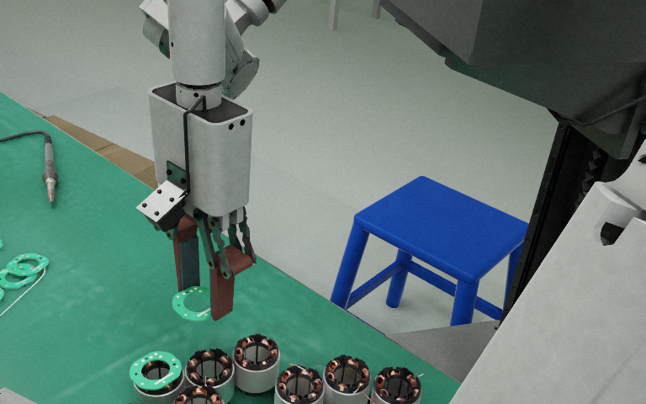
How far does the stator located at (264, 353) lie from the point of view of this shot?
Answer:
62.5 cm
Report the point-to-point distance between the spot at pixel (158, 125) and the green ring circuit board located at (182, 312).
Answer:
17.5 cm
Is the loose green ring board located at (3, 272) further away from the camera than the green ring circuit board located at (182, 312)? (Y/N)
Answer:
Y
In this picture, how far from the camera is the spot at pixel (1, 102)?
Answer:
110.7 cm
